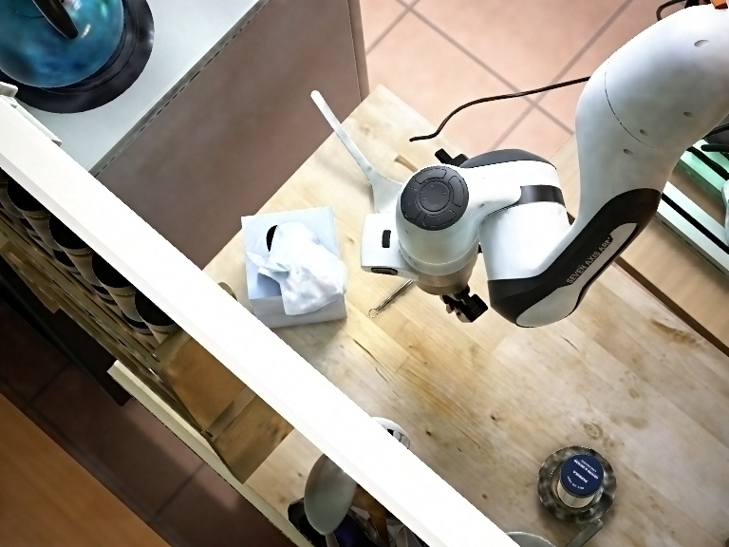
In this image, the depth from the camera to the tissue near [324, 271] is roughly 182 centimeters.
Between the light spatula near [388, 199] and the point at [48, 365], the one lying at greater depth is the point at [48, 365].
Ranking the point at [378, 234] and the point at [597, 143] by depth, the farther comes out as the point at [378, 234].
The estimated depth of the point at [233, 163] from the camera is 243 centimeters.
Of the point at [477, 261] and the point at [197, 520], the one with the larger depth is the point at [197, 520].
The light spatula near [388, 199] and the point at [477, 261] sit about 15 centimeters from each other.
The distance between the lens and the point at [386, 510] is 166 centimeters.
